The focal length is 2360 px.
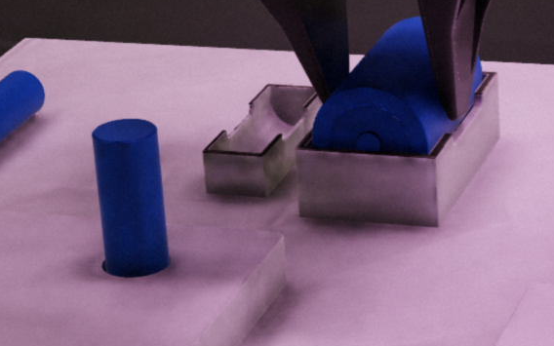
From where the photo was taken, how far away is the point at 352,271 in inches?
23.83

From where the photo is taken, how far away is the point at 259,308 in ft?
1.91

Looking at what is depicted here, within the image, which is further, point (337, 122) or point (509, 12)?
point (509, 12)

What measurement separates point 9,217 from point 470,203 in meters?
0.12

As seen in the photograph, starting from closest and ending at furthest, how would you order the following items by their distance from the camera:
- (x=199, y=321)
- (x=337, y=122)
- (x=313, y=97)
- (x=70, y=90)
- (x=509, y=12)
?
(x=199, y=321)
(x=337, y=122)
(x=313, y=97)
(x=70, y=90)
(x=509, y=12)

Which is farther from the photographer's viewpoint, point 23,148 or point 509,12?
point 509,12

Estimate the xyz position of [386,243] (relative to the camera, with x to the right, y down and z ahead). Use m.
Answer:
(0.029, 0.018, 0.620)

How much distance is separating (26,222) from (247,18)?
0.23 meters

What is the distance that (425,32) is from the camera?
2.003 feet

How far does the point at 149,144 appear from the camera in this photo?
1.870ft

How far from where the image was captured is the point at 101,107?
0.73 m

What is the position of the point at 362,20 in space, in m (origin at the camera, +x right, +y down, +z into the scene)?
(0.029, -0.052, 0.812)

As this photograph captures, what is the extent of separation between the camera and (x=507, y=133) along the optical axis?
687 mm

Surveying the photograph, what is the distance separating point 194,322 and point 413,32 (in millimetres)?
140

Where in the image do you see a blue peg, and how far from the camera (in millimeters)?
(128,171), 569 millimeters

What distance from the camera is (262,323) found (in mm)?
581

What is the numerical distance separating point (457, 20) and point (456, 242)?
58 millimetres

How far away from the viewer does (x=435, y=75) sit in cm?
62.4
